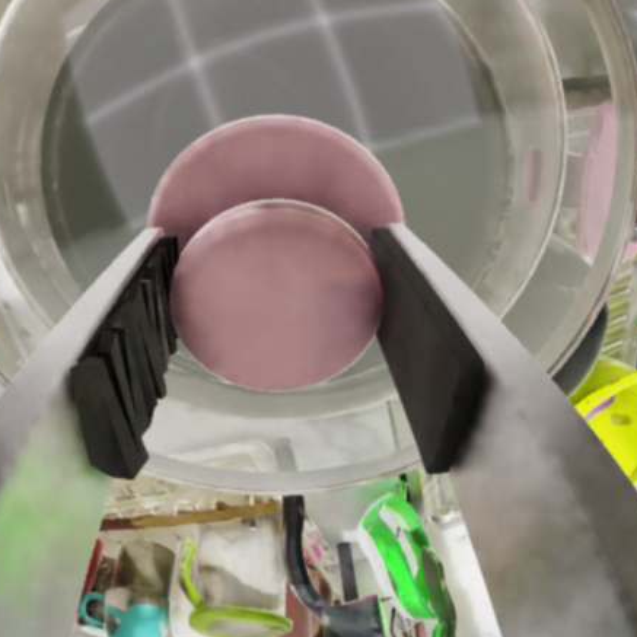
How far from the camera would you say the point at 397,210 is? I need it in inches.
3.8 inches
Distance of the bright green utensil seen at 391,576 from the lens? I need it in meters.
0.303 meters
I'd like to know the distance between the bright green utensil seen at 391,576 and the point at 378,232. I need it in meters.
0.326 meters
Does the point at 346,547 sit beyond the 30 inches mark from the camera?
No
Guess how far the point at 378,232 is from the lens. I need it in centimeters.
8.1 centimeters
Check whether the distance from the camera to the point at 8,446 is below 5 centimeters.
Yes
